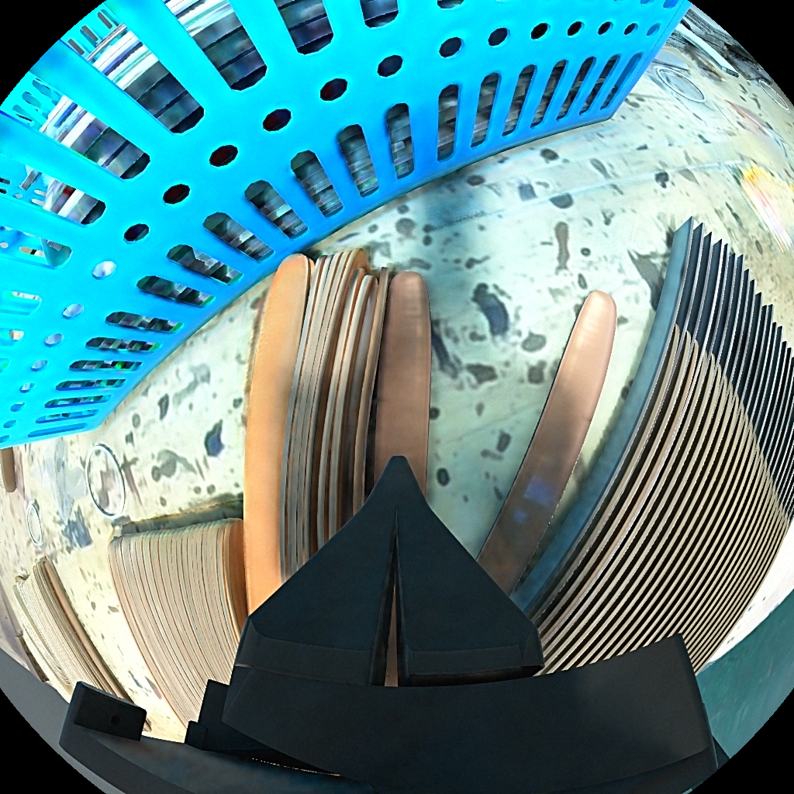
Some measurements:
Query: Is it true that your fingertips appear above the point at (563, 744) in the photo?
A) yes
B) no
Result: A)
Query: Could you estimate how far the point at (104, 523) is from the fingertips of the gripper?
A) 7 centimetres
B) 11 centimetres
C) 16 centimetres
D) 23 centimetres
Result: D)
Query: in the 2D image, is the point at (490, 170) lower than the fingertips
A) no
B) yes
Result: A)
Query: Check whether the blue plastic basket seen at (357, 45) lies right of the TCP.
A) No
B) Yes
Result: A)
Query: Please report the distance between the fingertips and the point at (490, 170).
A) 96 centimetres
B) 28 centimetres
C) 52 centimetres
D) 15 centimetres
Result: D)
